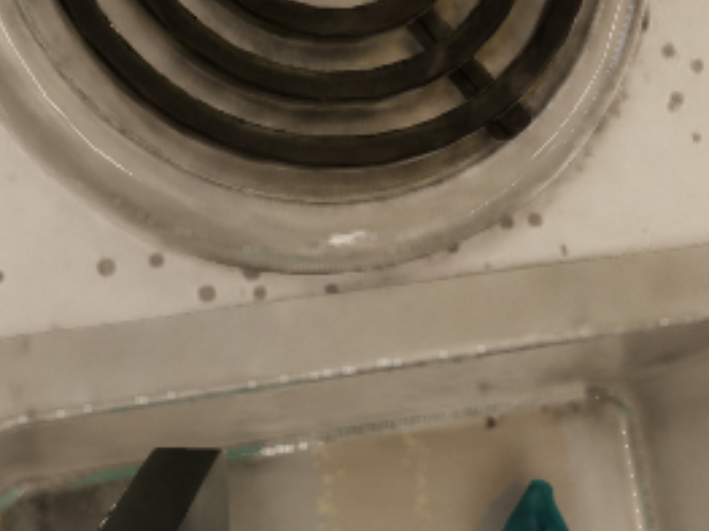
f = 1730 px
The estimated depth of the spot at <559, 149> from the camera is 317mm.
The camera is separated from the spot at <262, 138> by 297mm.
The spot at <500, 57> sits 321mm from the camera.
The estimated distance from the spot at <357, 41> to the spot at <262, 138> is 26mm.
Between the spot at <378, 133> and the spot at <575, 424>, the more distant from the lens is the spot at <575, 424>.
